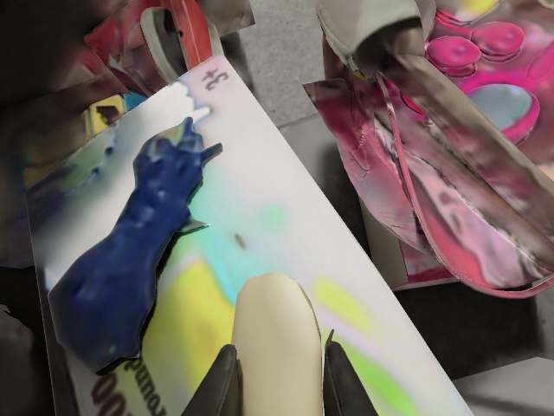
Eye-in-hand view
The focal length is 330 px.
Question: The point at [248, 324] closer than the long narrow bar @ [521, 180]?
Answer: Yes.

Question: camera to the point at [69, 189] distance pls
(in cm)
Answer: 22.6 cm.

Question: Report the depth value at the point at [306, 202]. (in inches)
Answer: 7.3 in.

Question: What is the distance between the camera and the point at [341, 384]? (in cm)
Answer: 7.7 cm.

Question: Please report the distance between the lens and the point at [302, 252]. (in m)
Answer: 0.177 m.

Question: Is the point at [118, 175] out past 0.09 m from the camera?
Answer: Yes.

